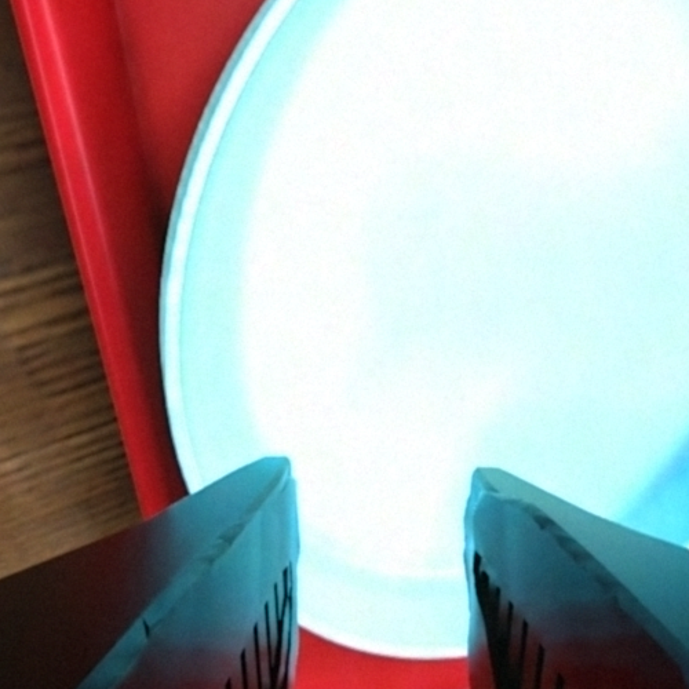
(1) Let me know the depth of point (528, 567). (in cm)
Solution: 6.1
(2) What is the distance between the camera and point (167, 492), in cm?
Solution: 15.3
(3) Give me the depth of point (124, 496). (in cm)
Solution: 17.1
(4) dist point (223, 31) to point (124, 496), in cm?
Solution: 9.9
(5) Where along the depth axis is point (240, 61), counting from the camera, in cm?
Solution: 11.1
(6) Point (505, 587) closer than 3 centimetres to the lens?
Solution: No
